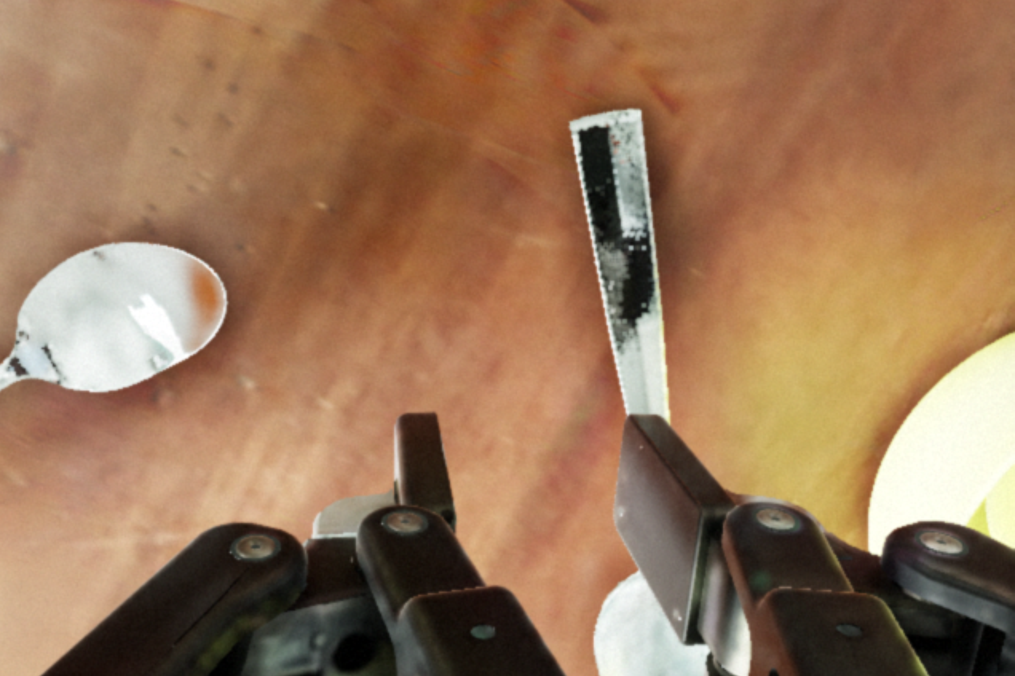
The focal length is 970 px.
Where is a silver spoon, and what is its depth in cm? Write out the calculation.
Location: (618, 150)
Opposite edges: (597, 272), (657, 265)
Size in the image = sqrt((657 - 597)^2 + (272 - 265)^2) = 60 px
Physical size: about 1.3 cm
Depth = focal length * physical size / size in the image = 970 * 1.3 / 60 = 21.0 cm
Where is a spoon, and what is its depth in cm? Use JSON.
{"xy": [112, 346], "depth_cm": 21.2}
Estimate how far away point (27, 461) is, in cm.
22.3
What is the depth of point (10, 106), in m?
0.198
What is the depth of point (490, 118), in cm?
20.3
